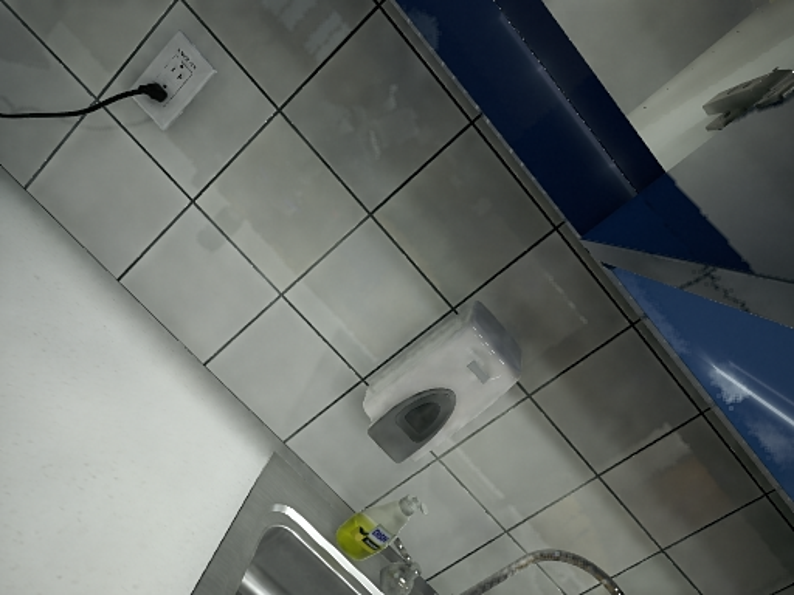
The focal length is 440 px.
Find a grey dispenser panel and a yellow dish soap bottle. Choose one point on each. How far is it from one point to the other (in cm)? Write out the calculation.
Grey dispenser panel: at (408, 417), depth: about 65.2 cm
Yellow dish soap bottle: at (365, 524), depth: about 72.9 cm
Difference across the image: about 21.0 cm
Depth difference = 72.9 - 65.2 = 7.7 cm
Total distance = sqrt(difference across the image^2 + depth difference^2) = sqrt(21.0^2 + 7.7^2) = 22.4 cm
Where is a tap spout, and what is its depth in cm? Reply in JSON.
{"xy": [577, 560], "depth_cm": 70.9}
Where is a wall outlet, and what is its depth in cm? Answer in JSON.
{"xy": [191, 78], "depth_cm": 64.7}
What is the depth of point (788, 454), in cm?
34.6
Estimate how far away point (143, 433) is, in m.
0.604
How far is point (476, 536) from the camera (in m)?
0.838
